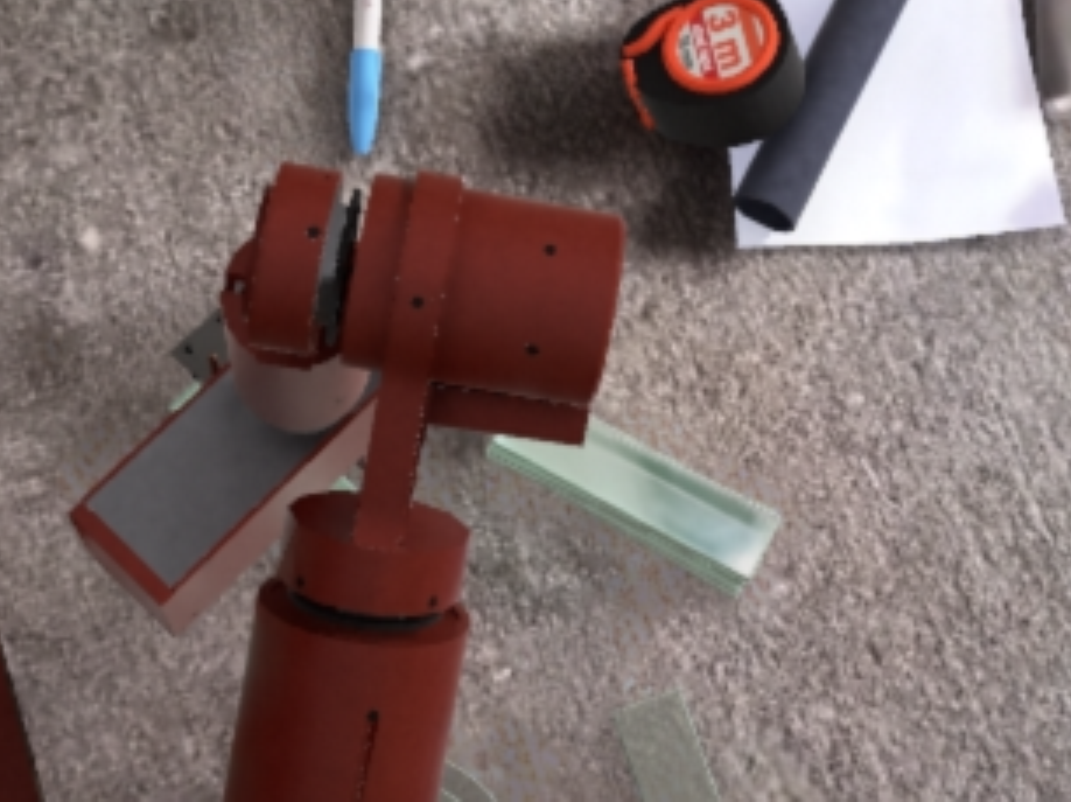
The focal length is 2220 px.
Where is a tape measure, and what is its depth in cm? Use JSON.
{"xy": [705, 82], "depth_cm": 96.2}
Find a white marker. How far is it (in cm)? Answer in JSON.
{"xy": [365, 103], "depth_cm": 98.0}
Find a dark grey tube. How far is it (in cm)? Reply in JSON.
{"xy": [862, 26], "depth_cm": 100.8}
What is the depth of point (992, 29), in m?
1.05
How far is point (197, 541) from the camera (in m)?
0.70
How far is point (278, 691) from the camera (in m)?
0.60
